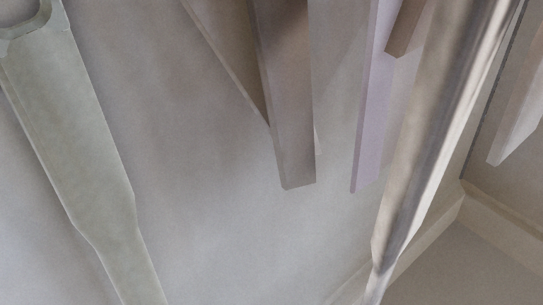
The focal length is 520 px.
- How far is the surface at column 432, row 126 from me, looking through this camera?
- about 92 millimeters
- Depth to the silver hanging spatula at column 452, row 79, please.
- about 83 millimeters
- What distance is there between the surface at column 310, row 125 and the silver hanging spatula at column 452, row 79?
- about 70 millimeters
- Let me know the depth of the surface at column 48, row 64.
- about 99 millimeters
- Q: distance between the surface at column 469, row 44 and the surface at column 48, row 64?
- about 75 millimeters
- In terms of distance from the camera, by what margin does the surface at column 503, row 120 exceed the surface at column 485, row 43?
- about 109 millimeters
